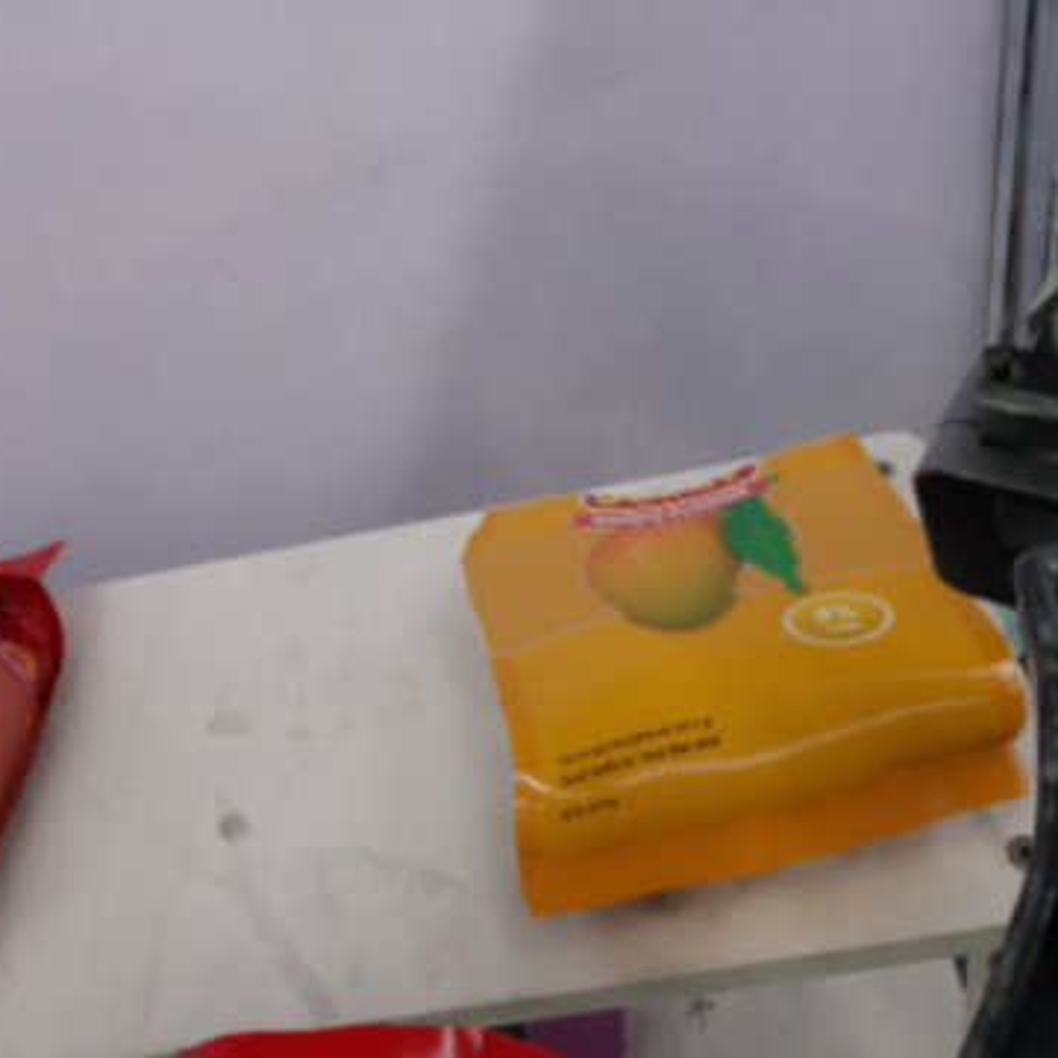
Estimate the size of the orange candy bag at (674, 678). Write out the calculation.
Physical size ≈ 13.1 cm
Edges: (502, 715), (983, 613)
Size in the image = sqrt((983 - 502)^2 + (715 - 613)^2) = 492 px
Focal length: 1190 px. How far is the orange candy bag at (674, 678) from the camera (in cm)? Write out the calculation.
Depth = focal length * physical size / size in the image = 1190 * 13.1 / 492 = 31.7 cm
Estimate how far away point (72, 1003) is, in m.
0.353
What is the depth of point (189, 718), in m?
0.423
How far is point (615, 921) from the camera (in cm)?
33.8
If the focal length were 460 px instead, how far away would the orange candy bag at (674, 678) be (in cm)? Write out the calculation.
Depth = focal length * physical size / size in the image = 460 * 13.1 / 492 = 12.2 cm
